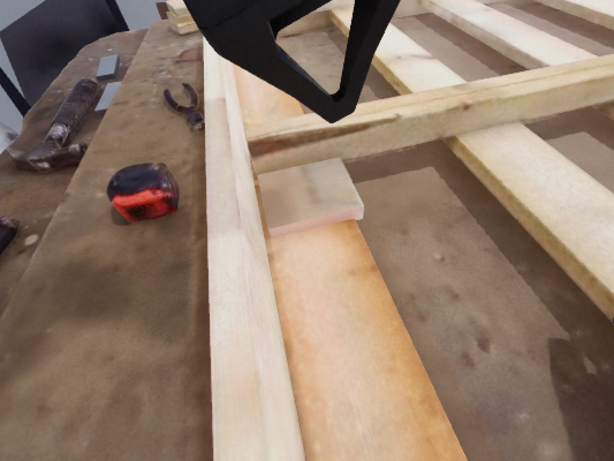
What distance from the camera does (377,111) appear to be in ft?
0.906

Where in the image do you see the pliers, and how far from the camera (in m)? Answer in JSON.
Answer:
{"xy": [197, 118], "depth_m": 0.432}

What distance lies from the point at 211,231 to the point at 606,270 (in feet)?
0.900

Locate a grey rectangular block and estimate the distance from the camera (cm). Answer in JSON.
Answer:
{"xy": [110, 62], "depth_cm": 64.9}

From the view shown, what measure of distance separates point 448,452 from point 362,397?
50mm

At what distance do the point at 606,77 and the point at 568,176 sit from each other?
145mm

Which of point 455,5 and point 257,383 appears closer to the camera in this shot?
point 257,383

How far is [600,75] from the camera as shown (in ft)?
0.924

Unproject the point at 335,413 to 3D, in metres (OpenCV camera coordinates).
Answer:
(0.017, 0.105, 0.159)

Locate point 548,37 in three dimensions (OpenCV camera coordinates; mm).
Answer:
(404, -323, 441)

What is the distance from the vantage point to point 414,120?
0.275m

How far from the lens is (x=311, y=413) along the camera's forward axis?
0.161 m

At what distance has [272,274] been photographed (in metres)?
0.219

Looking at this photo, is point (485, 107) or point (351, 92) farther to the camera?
point (485, 107)

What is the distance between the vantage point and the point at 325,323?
0.191 metres

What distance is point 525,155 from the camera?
274 millimetres

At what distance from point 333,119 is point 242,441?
137 millimetres

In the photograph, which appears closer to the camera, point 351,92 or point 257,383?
point 257,383

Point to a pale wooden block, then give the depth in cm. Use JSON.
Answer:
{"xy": [313, 191], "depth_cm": 25.1}

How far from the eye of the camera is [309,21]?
24.81 inches
